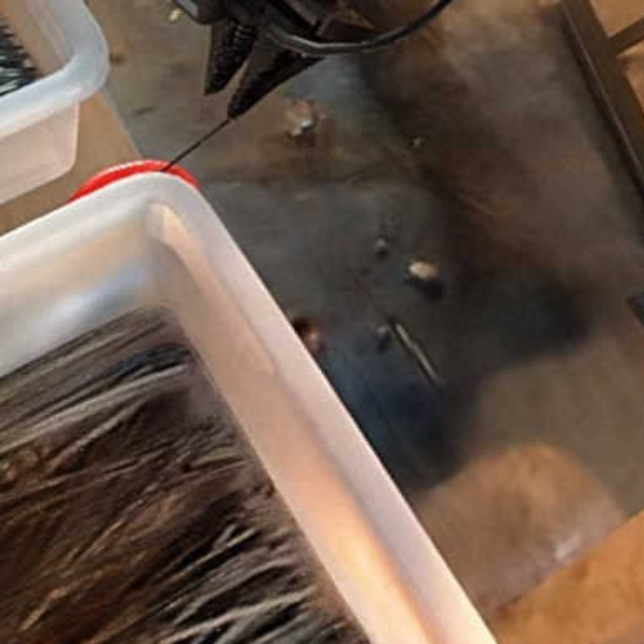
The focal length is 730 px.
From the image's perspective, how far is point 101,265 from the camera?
409 millimetres

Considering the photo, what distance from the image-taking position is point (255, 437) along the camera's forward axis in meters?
0.447

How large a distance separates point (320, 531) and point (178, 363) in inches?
5.36

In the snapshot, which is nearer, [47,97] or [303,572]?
[47,97]

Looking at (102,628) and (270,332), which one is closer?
(270,332)

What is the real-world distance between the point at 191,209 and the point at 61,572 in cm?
22.3

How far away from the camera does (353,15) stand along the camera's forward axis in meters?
0.476

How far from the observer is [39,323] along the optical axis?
16.50 inches

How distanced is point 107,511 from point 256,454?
3.80 inches

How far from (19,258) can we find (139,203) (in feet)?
0.229

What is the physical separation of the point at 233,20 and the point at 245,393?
24.2 centimetres

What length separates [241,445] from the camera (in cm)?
45.7

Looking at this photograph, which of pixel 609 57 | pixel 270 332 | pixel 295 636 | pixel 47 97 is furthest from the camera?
pixel 609 57

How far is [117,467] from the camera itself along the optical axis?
0.438m

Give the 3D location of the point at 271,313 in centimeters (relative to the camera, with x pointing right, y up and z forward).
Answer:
(-2.7, 0.4, 37.4)

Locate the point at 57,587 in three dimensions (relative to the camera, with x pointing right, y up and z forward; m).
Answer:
(-0.154, -0.154, 0.412)

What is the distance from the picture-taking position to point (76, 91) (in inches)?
15.78

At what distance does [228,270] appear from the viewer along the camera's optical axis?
37.8cm

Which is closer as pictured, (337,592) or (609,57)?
(337,592)

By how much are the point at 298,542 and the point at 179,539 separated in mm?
72

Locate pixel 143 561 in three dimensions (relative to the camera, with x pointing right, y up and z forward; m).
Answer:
(-0.106, -0.140, 0.421)

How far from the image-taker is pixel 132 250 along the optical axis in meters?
0.416

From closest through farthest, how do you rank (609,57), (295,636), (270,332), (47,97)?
(270,332), (47,97), (295,636), (609,57)
